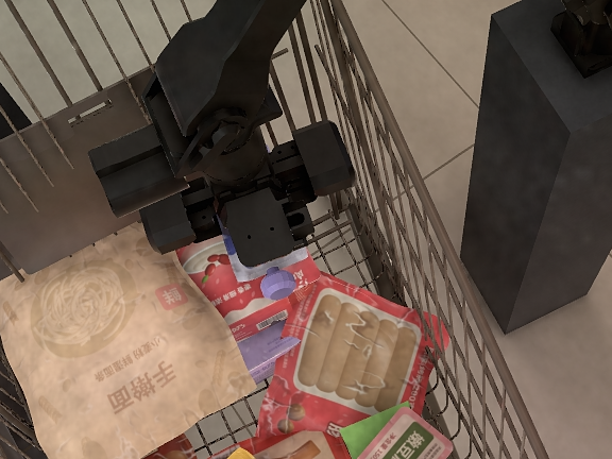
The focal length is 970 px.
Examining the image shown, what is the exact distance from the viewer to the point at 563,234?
1.128m

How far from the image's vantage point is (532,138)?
0.954m

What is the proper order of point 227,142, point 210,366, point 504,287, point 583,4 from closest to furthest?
1. point 227,142
2. point 583,4
3. point 210,366
4. point 504,287

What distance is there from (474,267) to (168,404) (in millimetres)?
693

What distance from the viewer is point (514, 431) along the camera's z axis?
74.6cm

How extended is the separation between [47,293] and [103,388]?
0.385 feet

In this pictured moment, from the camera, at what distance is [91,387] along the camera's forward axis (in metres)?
0.892

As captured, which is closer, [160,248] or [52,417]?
[160,248]

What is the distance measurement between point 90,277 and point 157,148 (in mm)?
265

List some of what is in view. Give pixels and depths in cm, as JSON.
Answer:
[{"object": "shopping cart", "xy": [37, 180], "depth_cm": 88.4}]

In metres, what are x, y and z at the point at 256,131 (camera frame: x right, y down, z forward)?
(-0.038, -0.075, 0.742)

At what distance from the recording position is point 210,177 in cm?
77.8

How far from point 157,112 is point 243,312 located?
0.919 feet

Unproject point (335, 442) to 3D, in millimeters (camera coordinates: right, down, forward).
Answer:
(29, 215, 983)

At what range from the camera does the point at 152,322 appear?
2.990ft

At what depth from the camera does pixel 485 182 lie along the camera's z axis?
1187 millimetres

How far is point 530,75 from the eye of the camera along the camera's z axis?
0.883 m

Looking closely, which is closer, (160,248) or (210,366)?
(160,248)
